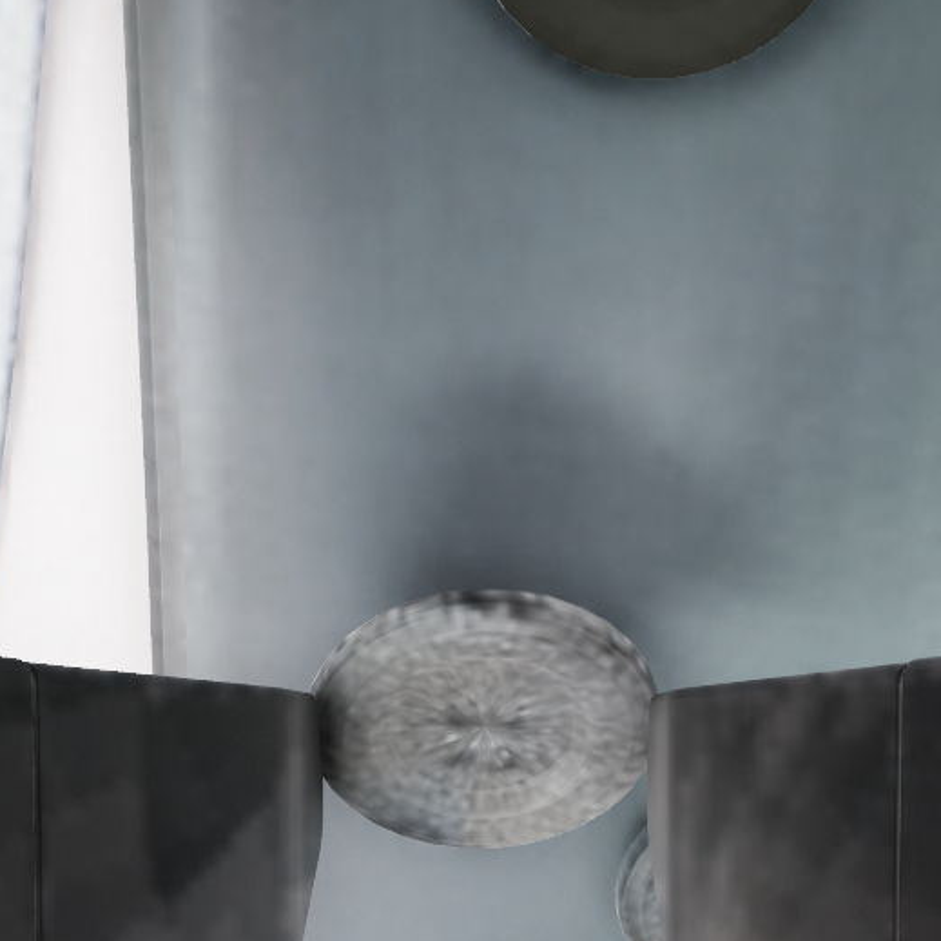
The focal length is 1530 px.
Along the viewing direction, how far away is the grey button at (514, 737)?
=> Approx. 10.9 centimeters
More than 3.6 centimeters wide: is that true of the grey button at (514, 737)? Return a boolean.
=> False
